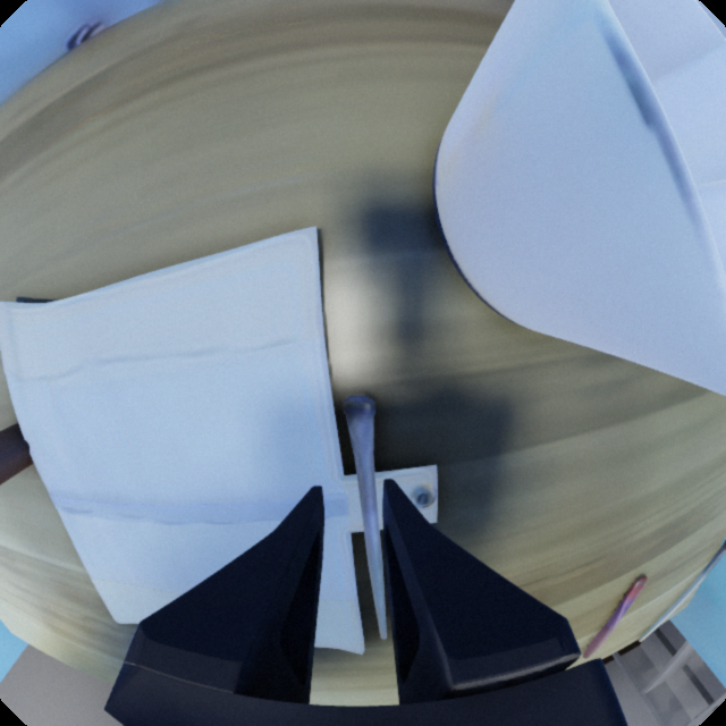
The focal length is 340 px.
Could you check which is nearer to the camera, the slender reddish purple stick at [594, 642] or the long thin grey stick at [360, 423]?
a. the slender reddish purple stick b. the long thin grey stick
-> b.
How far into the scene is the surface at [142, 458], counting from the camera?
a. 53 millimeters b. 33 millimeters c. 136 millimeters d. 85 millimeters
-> c.
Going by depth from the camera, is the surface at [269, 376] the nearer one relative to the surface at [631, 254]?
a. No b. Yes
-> a.
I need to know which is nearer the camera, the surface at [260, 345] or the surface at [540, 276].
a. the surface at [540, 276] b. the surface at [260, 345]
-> a.
